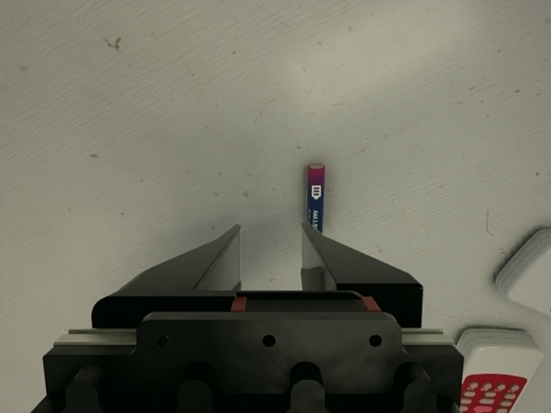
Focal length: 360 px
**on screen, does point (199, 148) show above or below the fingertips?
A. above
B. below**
A. above

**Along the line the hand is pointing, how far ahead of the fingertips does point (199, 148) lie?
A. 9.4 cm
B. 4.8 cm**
B. 4.8 cm

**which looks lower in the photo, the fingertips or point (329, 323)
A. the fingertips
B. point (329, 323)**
B. point (329, 323)

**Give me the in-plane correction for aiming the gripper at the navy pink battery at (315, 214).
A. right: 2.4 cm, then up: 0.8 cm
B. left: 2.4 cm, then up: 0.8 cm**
A. right: 2.4 cm, then up: 0.8 cm

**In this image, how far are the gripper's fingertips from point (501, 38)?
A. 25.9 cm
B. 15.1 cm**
B. 15.1 cm

